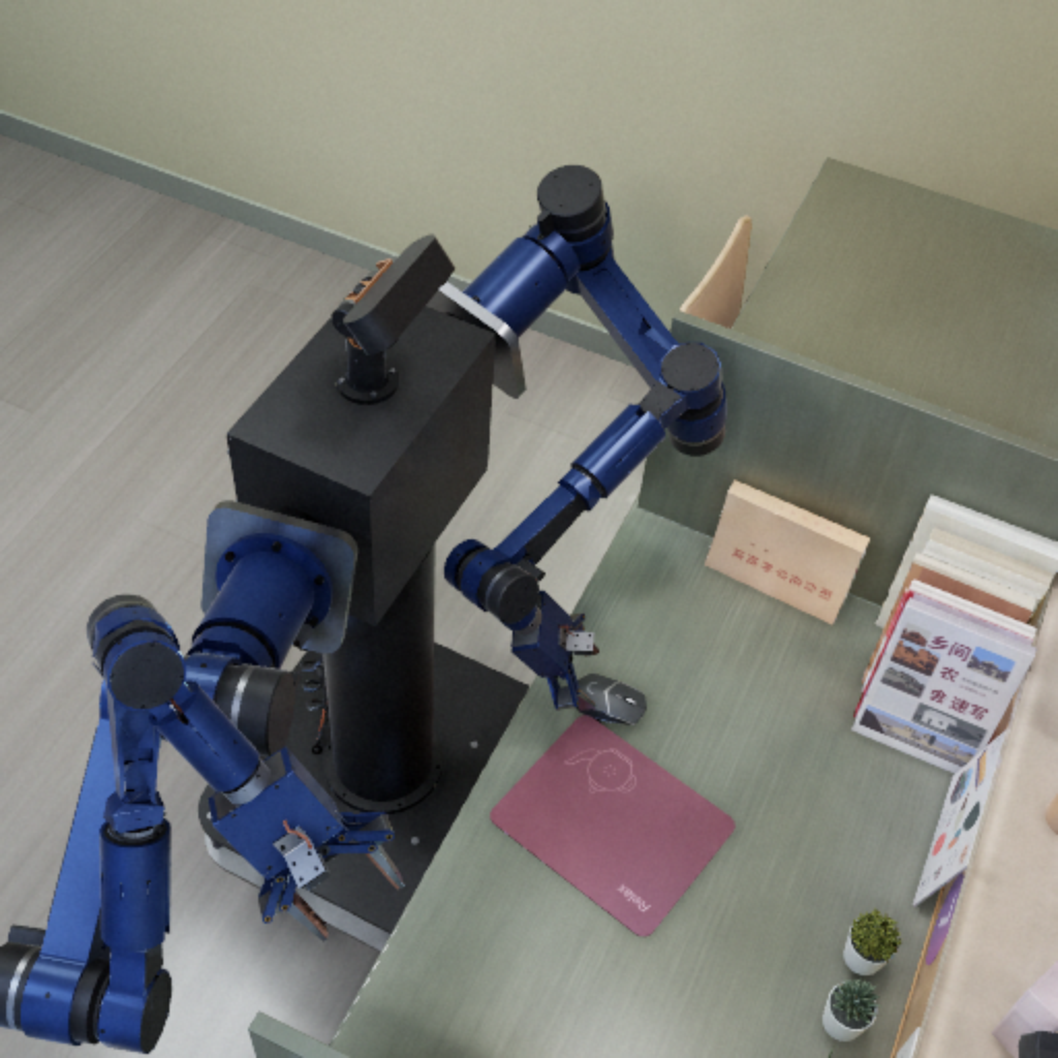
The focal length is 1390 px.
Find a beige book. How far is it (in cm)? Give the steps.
Location: (813, 550)
Endpoints: (719, 524), (853, 582)
Size in pixels = √((853 - 719)² + (582 - 524)²) = 146 px
Real size ≈ 20.9 cm
Distance = focal length · real size / size in pixels = 1390 · 20.9 / 146 = 199.0 cm
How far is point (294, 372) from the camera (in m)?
1.57
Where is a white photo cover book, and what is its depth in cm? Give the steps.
Location: (963, 674)
Endpoints: (880, 661), (1001, 714)
Size in pixels = √((1001 - 880)² + (714 - 661)²) = 132 px
Real size ≈ 16.7 cm
Distance = focal length · real size / size in pixels = 1390 · 16.7 / 132 = 175.9 cm
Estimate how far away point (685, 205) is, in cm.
298.4
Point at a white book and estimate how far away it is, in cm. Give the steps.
Location: (1011, 573)
Endpoints: (932, 531), (1045, 591)
Size in pixels = √((1045 - 932)² + (591 - 531)²) = 128 px
Real size ≈ 16.2 cm
Distance = focal length · real size / size in pixels = 1390 · 16.2 / 128 = 175.9 cm
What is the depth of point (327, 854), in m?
1.23
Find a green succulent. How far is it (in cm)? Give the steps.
Location: (844, 1011)
Endpoints: (825, 1010), (878, 1010)
Size in pixels = 878 - 825 = 53 px
Real size ≈ 6.4 cm
Distance = focal length · real size / size in pixels = 1390 · 6.4 / 53 = 167.8 cm
